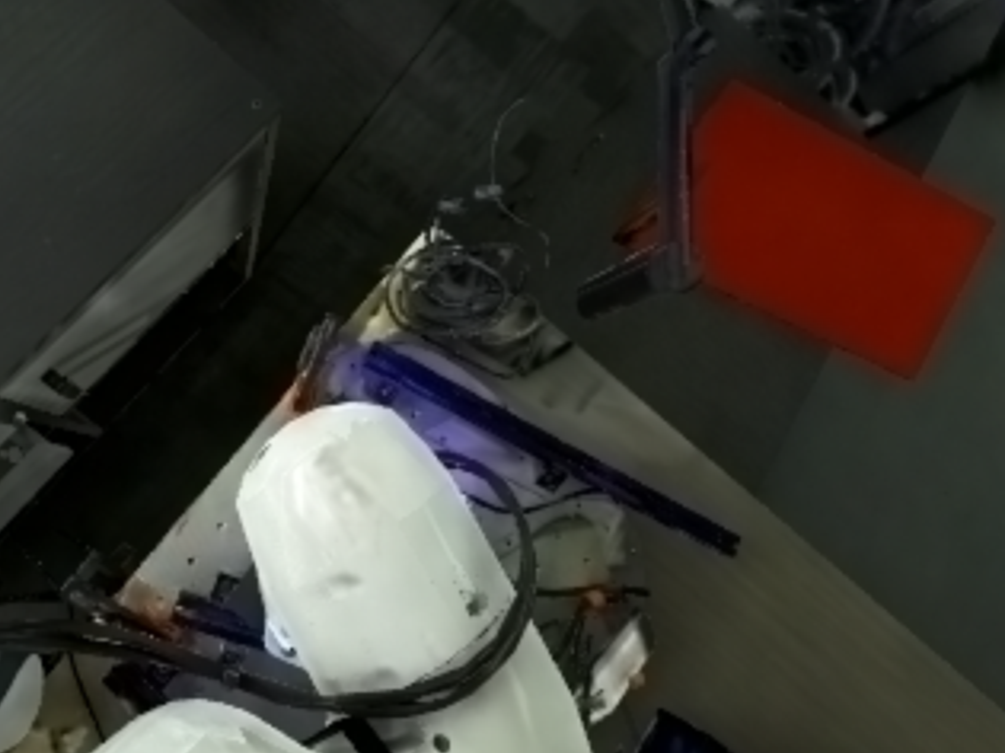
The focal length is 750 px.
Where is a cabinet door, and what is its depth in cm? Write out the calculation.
Position in the image: (74, 349)
Edges: (27, 404), (261, 170)
Span in pixels = sqrt((261 - 27)^2 + (404 - 170)^2) = 331 px
True span ≈ 37.4 cm
Distance = focal length * true span / span in pixels = 750 * 37.4 / 331 = 84.7 cm
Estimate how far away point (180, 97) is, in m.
0.756
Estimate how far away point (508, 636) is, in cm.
33.1
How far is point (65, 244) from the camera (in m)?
0.701
